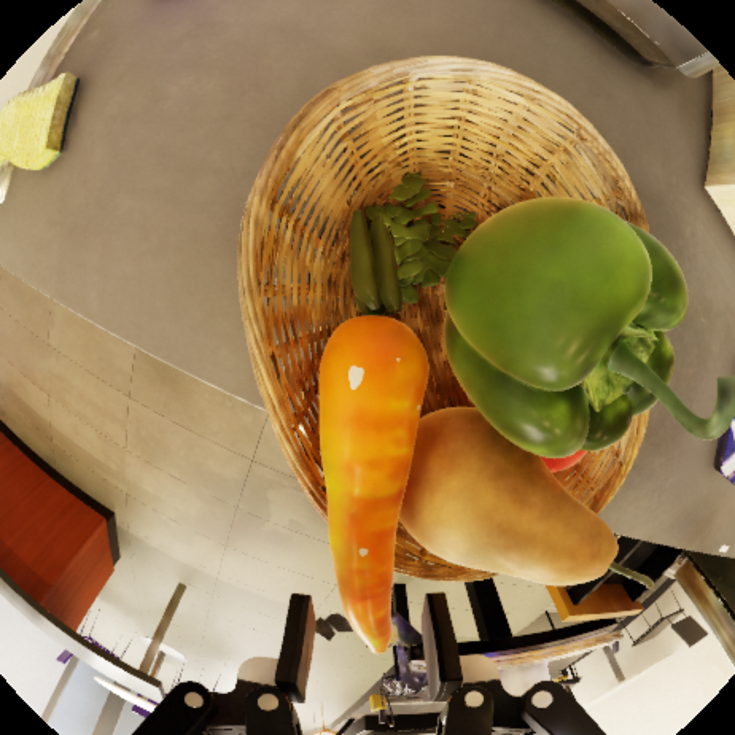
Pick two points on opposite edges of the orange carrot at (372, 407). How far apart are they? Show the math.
True size ≈ 3.5 cm
Edges: (319, 396), (419, 417)
Size in the image = √((419 - 319)² + (417 - 396)²) = 102 px
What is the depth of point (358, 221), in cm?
11.6
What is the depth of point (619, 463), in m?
0.12
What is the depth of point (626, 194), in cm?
8.0
